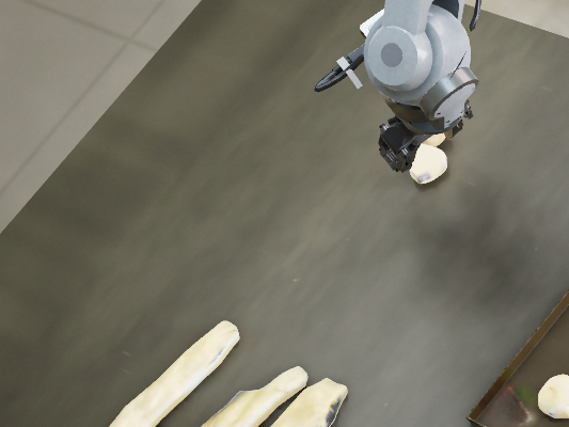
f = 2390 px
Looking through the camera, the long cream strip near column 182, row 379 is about 2.48 metres away.
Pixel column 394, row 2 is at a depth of 2.16 metres.
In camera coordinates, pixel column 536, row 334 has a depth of 2.36 metres.
